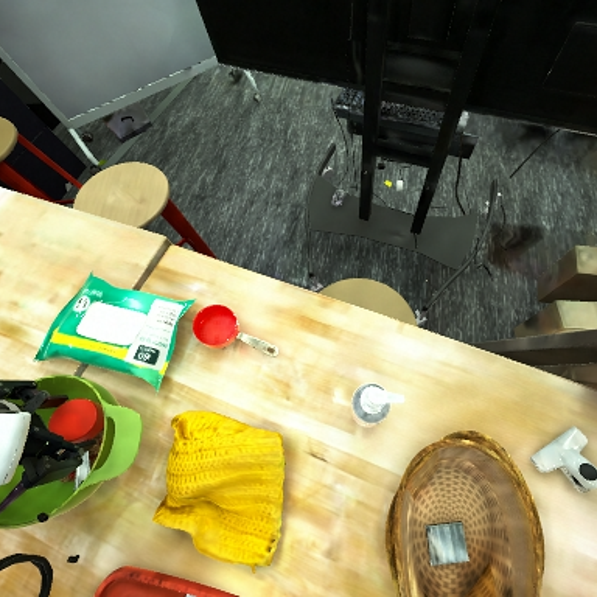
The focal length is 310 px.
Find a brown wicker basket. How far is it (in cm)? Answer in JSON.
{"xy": [507, 543], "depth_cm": 39.6}
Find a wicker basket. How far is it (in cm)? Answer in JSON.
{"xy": [460, 436], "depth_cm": 42.5}
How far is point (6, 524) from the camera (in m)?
0.383
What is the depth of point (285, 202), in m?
1.910
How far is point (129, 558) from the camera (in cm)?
43.7
